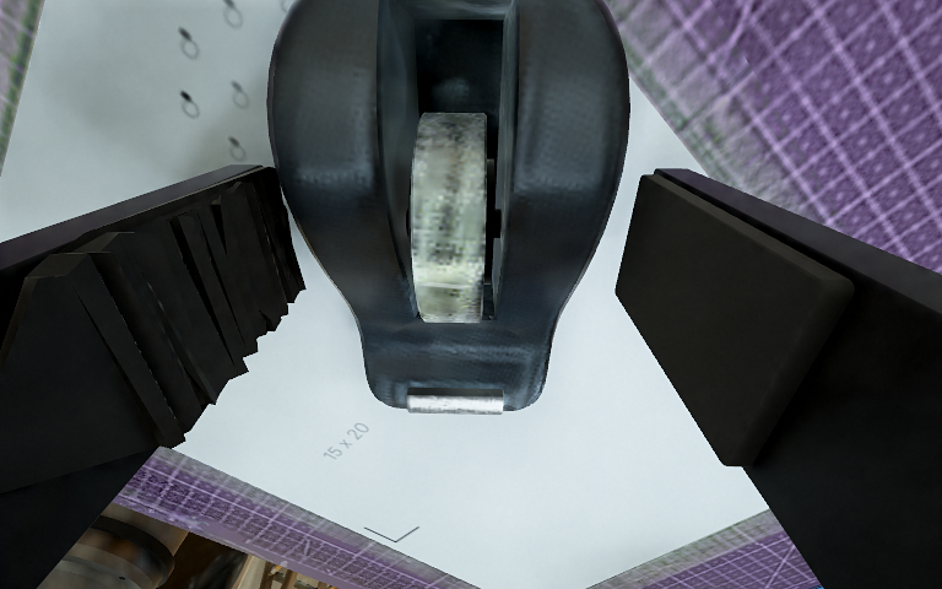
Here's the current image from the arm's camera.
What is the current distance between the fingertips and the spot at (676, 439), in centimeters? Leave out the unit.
13.2
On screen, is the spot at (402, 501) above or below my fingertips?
Below.
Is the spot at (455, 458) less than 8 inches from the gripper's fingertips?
Yes.
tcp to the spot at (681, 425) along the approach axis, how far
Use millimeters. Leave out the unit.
27
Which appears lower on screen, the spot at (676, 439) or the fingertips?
The spot at (676, 439).
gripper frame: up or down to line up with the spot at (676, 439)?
down
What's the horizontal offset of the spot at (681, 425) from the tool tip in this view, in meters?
right 0.085
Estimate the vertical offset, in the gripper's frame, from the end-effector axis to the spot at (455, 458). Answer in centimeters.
down 11.1
